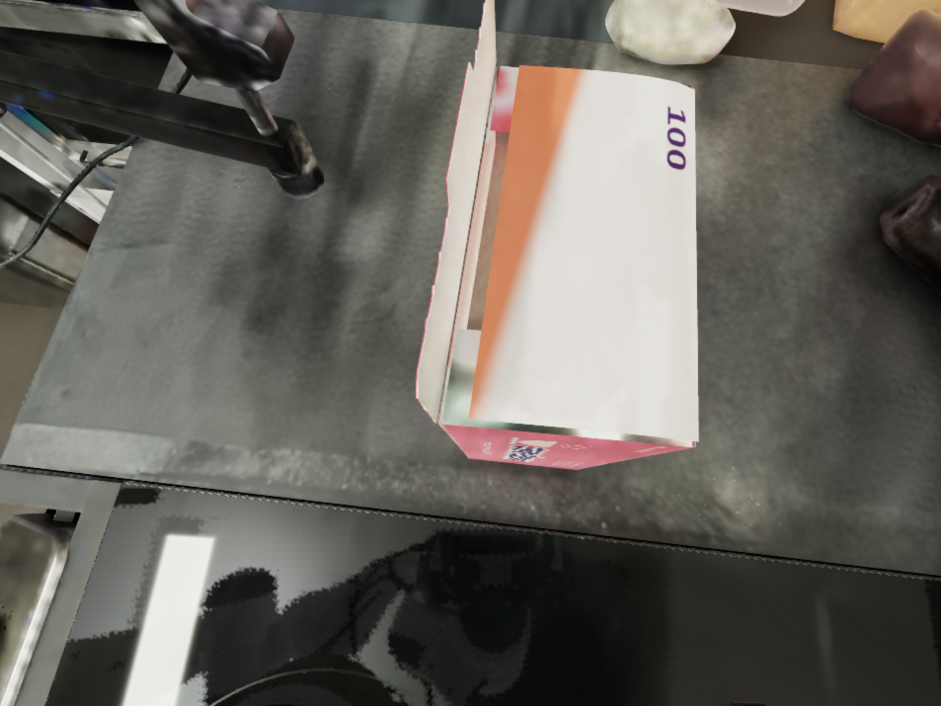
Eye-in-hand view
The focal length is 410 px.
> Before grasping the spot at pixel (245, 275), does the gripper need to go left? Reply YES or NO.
YES.
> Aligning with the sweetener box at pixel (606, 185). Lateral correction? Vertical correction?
Shift it 29 millimetres to the right and 111 millimetres up.
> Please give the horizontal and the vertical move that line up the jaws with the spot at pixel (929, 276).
287 millimetres to the right and 65 millimetres up should do it.
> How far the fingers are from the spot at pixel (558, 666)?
147 millimetres in a straight line.
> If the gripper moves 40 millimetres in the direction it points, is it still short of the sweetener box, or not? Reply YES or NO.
YES.
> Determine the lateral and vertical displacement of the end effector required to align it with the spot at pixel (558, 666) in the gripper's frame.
In the gripper's frame, pointing the fingers straight at the spot at pixel (558, 666) calls for a shift of 28 millimetres to the right and 120 millimetres down.
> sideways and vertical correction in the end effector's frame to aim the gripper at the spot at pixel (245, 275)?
To line the gripper up with the spot at pixel (245, 275) in its own frame, it should move 177 millimetres to the left and 66 millimetres up.
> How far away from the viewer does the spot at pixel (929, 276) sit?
It's about 276 millimetres away.
